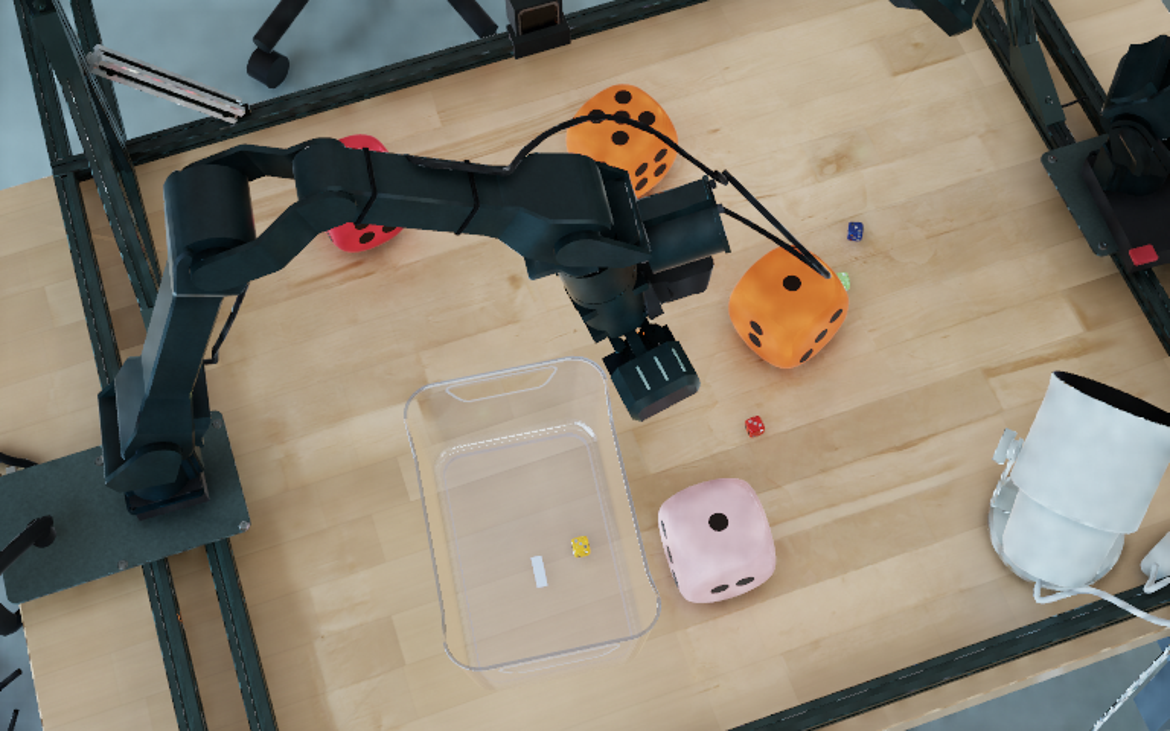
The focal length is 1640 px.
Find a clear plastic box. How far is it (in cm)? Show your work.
Pixel: (497, 462)
Edge pixels: (429, 544), (633, 503)
Apparent span = √((633 - 429)² + (544 - 503)²) = 208 px
Actual span ≈ 17.0 cm
Distance = focal length · actual span / apparent span = 1640 · 17.0 / 208 = 134.0 cm
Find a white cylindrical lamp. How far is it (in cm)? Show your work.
Pixel: (1048, 530)
Edge pixels: (1078, 376), (1078, 593)
Apparent span = 593 - 376 = 217 px
Actual span ≈ 17.8 cm
Distance = focal length · actual span / apparent span = 1640 · 17.8 / 217 = 134.5 cm
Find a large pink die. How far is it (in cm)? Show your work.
Pixel: (733, 524)
Edge pixels: (698, 484), (735, 595)
Apparent span = √((735 - 698)² + (595 - 484)²) = 117 px
Actual span ≈ 10.1 cm
Distance = focal length · actual span / apparent span = 1640 · 10.1 / 117 = 141.6 cm
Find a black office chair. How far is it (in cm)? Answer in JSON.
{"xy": [273, 72], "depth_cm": 255.8}
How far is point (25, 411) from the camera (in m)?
1.49
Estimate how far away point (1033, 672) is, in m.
1.35
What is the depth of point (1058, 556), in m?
1.29
